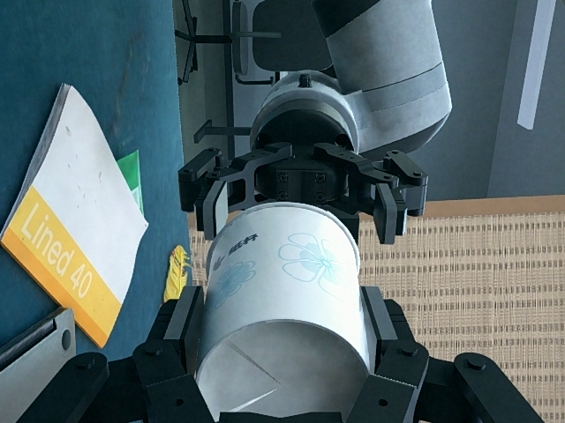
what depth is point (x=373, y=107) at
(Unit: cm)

The depth of point (x=373, y=107) is 46 cm.

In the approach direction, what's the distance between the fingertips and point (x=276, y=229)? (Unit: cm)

The gripper's remaining advance to be level with point (x=276, y=229) is 1 cm.

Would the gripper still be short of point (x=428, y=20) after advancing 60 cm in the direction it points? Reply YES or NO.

NO

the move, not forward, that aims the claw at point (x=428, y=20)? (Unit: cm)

In the plane normal to the approach direction, the tool must move to align with point (x=428, y=20) by 12 cm to the right and 10 cm up.

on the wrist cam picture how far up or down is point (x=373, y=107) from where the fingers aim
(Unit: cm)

In the gripper frame, the vertical correction needed to align with point (x=373, y=107) is 3 cm up.

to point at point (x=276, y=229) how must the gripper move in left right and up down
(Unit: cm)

Before approaching point (x=276, y=229), the arm must first move 0 cm to the left and 3 cm up.

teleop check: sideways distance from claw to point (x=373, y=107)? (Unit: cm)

The sideways correction needed to align the end effector with point (x=373, y=107) is 8 cm to the right.

